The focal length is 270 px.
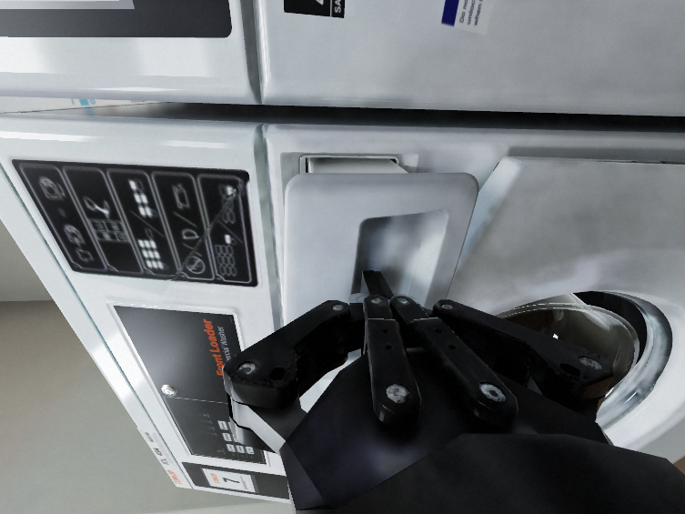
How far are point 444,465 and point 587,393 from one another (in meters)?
0.07

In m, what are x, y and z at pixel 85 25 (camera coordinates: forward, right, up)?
(0.155, -0.156, 0.140)

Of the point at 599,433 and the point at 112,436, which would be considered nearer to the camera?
the point at 599,433

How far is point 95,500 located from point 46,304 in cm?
97.3

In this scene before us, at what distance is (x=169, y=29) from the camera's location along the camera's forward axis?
15.5 centimetres

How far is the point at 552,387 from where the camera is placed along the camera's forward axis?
0.09 m

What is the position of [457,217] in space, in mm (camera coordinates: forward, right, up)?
(141, 57, 20)

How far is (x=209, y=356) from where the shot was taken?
1.000 feet

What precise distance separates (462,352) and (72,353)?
1335mm

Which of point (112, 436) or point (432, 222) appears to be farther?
point (112, 436)

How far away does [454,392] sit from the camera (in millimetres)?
79

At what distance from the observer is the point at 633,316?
398 mm

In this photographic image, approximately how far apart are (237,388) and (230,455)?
1.599 ft

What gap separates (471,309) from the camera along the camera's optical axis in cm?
12.1

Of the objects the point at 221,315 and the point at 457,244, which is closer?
the point at 457,244

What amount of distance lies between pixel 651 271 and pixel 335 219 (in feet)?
0.98

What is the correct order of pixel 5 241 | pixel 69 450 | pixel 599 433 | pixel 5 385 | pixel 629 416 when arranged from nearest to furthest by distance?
pixel 599 433
pixel 629 416
pixel 69 450
pixel 5 385
pixel 5 241

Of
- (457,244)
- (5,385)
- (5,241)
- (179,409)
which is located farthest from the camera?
(5,241)

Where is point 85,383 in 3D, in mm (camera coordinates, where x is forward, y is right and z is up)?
(817, -828, -404)

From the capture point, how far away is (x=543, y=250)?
0.22 metres

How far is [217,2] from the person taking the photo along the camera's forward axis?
0.15 m

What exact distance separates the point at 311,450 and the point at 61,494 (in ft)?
3.17

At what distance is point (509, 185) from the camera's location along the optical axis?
198mm
